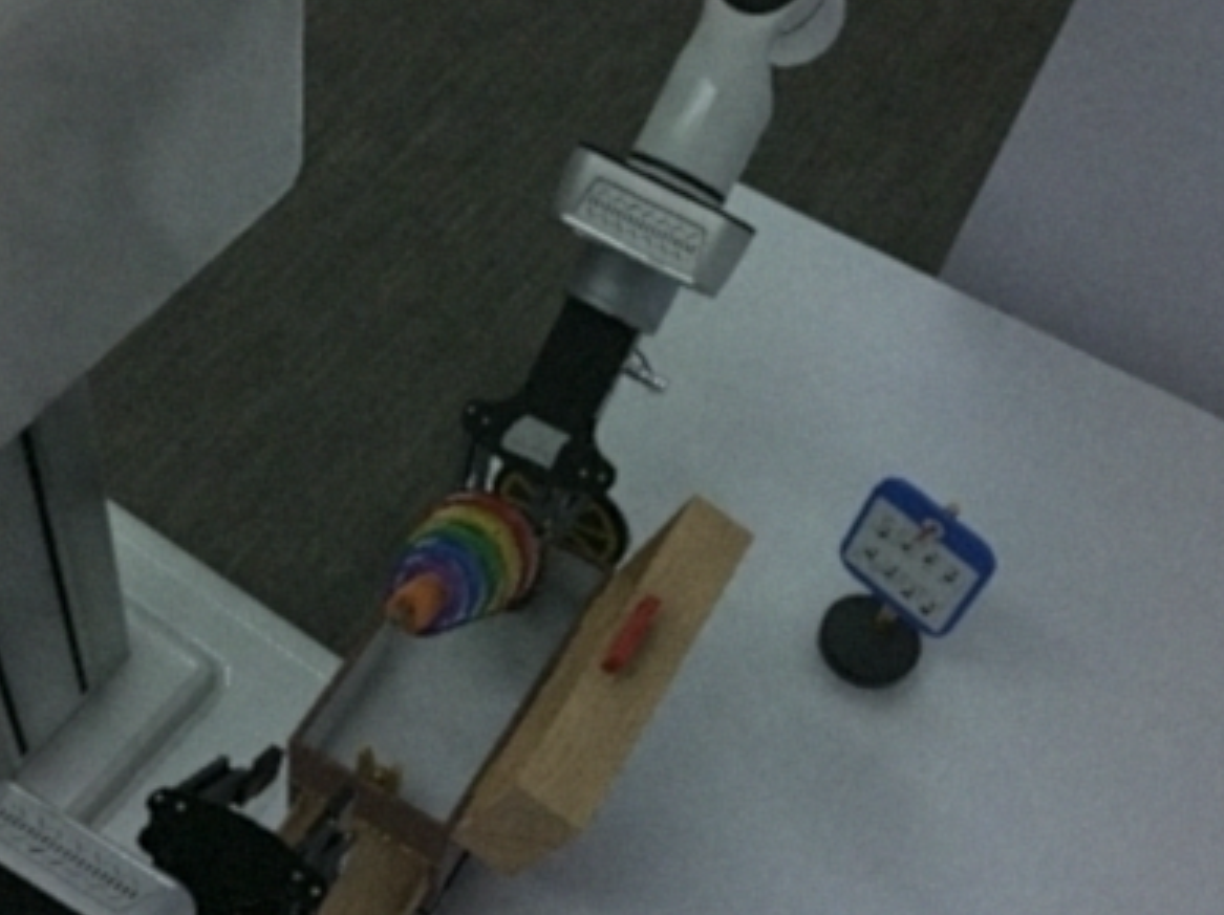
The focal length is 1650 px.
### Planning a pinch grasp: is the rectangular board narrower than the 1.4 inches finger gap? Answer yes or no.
No

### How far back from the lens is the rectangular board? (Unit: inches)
About 40.4 inches

